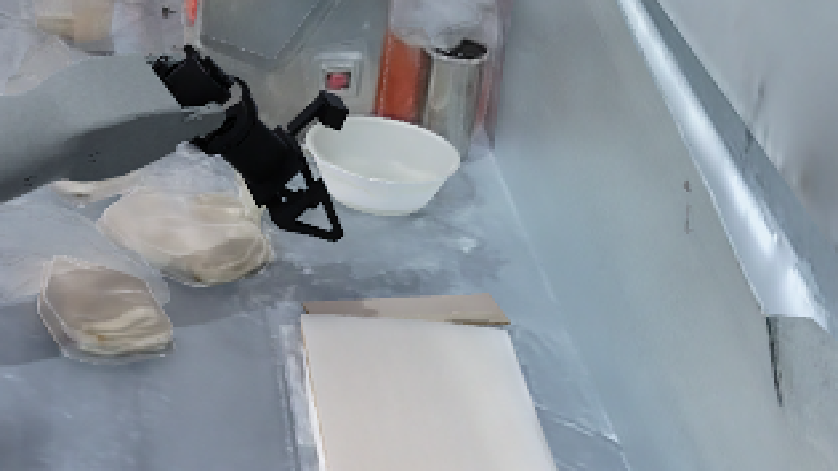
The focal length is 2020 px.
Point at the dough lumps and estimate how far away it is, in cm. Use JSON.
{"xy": [81, 283], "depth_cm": 221.5}
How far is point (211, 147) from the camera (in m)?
2.13
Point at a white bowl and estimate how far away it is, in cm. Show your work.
Position in the image: (400, 163)
Edge pixels: (316, 166), (459, 166)
Apparent span = 459 - 316 = 143 px
Actual span ≈ 18.4 cm
Distance = focal length · actual span / apparent span = 2020 · 18.4 / 143 = 259.9 cm
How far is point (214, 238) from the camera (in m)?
2.38
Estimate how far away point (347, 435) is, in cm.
201.1
